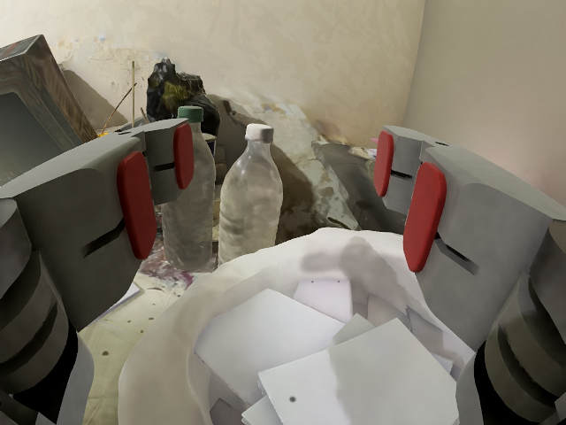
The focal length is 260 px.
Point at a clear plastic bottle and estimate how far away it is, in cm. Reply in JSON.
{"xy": [248, 201], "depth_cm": 28.0}
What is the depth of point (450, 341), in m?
0.174
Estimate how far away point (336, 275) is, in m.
0.266
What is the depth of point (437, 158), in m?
0.064
